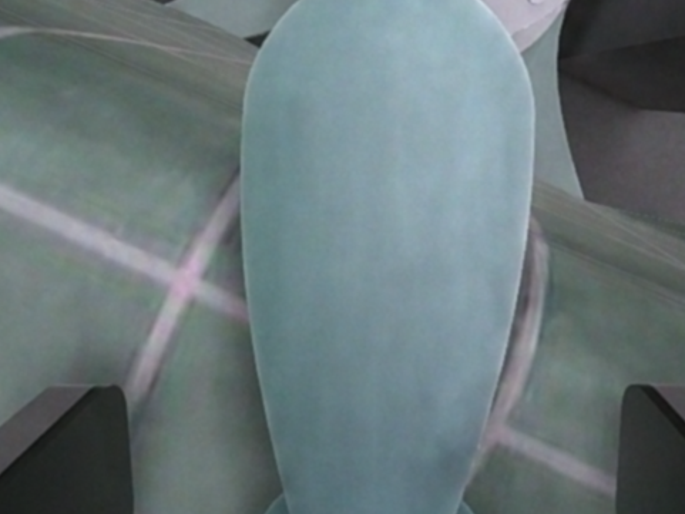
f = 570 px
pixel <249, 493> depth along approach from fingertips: 1.4 cm
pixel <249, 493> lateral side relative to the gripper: left
